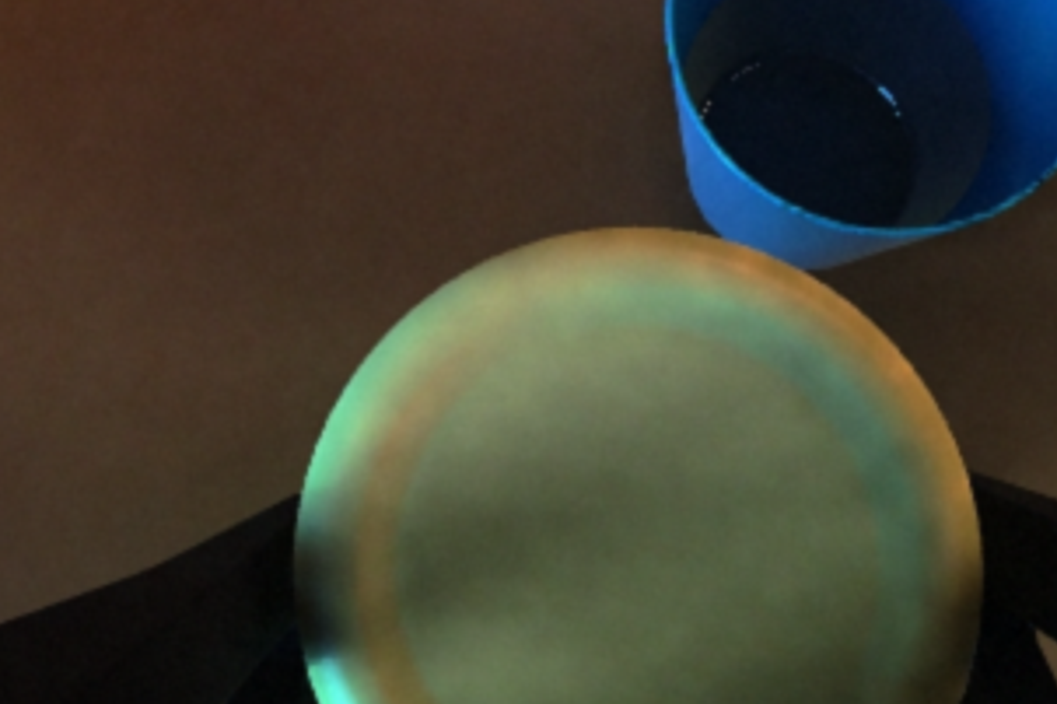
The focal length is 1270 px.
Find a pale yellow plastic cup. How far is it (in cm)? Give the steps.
Location: (670, 604)
Opposite edges: (294, 555), (982, 555)
Apparent size = 982 - 294 = 688 px
Actual size ≈ 5.4 cm
Distance from the camera = focal length × actual size / apparent size = 1270 × 5.4 / 688 = 10.0 cm
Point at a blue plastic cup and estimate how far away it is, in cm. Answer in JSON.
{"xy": [855, 1], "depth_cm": 26.8}
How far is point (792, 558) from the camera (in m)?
0.099
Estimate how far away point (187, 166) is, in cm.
30.8
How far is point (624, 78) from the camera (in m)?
0.309
